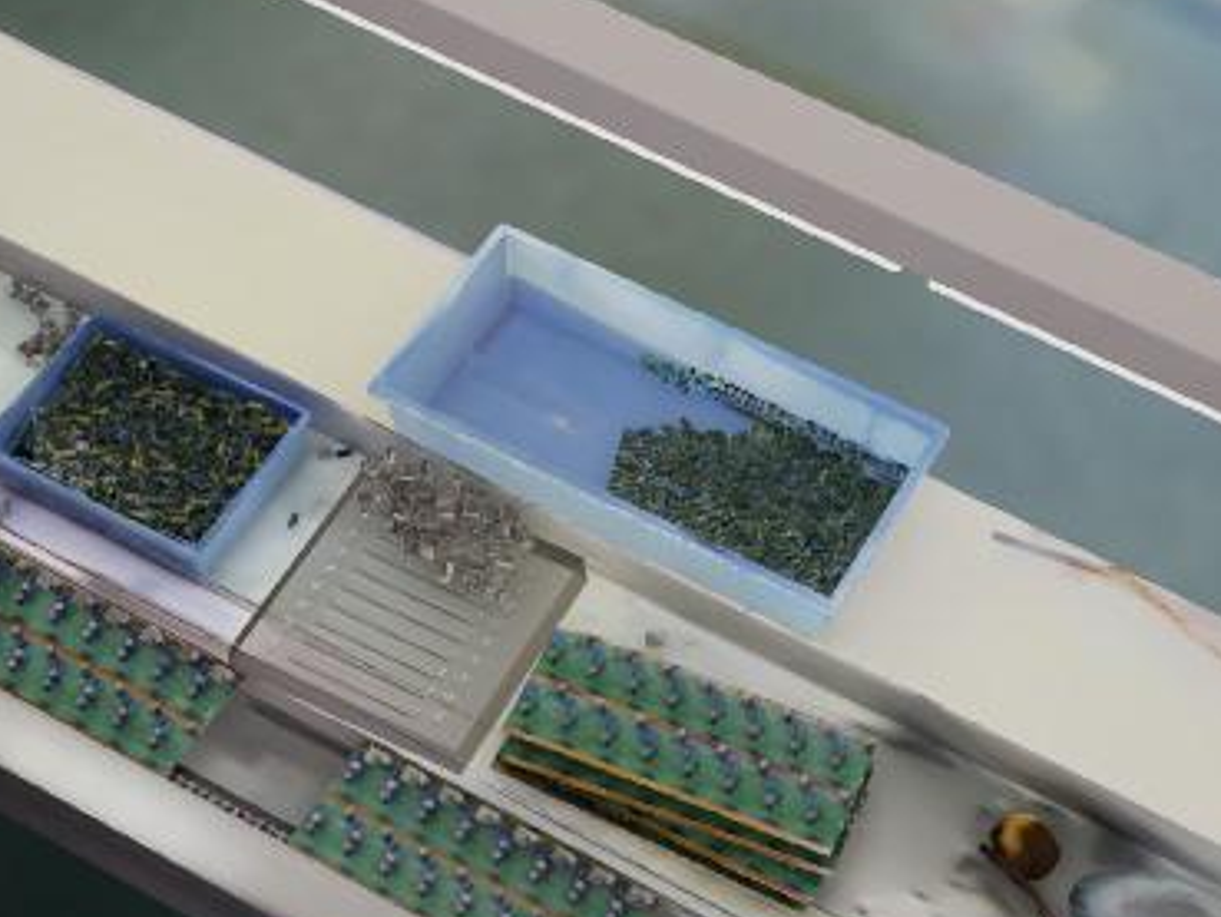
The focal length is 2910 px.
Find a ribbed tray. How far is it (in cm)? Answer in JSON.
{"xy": [368, 643], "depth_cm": 207.4}
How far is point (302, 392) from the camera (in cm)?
219.6
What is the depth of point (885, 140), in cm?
148.0
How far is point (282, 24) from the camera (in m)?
3.55
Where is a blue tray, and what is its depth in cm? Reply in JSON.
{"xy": [544, 322], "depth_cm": 244.7}
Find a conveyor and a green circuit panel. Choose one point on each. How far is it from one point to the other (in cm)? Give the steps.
Conveyor: at (269, 878), depth ≈ 197.8 cm
Green circuit panel: at (84, 670), depth ≈ 206.4 cm
Gap across the image ≈ 19.6 cm
Depth gap = 206.4 - 197.8 = 8.6 cm
Distance = sqrt(gap across the image^2 + depth gap^2) = sqrt(19.6^2 + 8.6^2) = 21.4 cm
